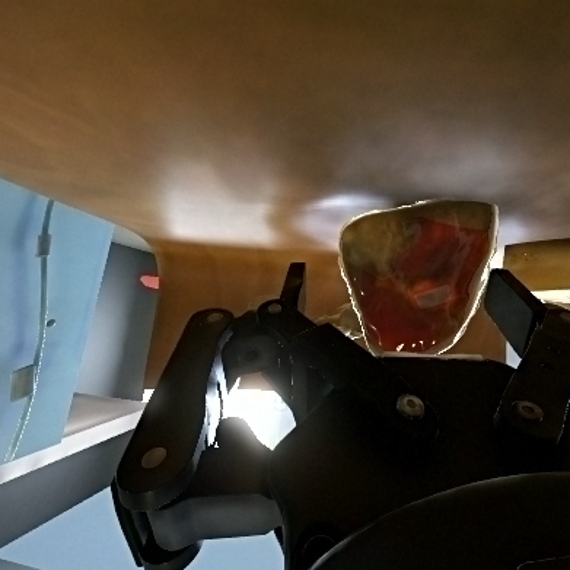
[request] Quick one: lateral offset from the jaws to the spot at pixel (185, 285)? Round it.
[reply] It's 17 cm left.
[request] How far ahead of the fingertips, along the approach axis, is the spot at pixel (185, 285)? Round it.
[reply] 13 cm along the approach axis.
[request] How far is it, along the gripper's heading, from the fingertips to the spot at pixel (337, 286)? Round it.
[reply] Around 14 cm to go.
